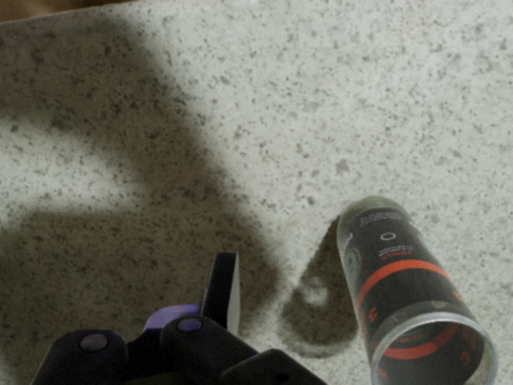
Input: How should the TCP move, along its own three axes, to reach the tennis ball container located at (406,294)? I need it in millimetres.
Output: right: 46 / down: 89 / forward: 137
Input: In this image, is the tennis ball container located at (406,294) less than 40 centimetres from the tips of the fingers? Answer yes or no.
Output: Yes
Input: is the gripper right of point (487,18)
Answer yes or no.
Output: No
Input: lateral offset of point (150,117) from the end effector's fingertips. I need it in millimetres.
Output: left: 147
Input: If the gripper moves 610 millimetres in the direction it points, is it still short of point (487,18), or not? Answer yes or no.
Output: No
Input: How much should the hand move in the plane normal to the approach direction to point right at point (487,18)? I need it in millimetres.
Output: right: 144 / up: 73
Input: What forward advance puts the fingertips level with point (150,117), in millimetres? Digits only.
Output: 313
